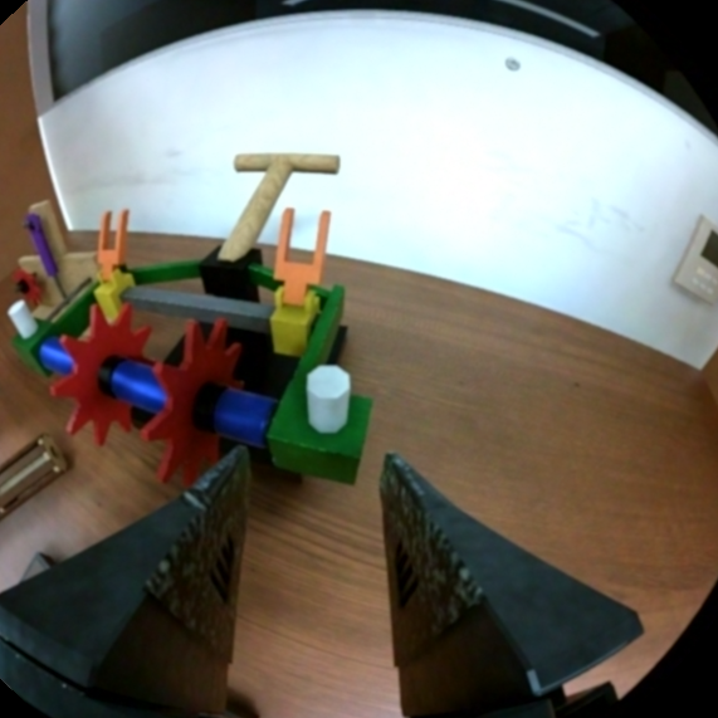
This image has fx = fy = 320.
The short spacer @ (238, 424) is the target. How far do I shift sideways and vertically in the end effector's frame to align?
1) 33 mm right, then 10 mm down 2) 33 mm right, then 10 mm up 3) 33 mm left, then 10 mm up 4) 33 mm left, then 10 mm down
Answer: 4
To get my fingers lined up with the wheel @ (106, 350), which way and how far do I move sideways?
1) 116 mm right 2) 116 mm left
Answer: 2
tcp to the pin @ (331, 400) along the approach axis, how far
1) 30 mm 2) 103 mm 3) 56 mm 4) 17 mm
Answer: 4
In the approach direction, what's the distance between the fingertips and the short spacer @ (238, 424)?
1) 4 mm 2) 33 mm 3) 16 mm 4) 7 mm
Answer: 2
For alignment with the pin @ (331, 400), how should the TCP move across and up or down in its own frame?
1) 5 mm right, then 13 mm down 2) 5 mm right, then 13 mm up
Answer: 2
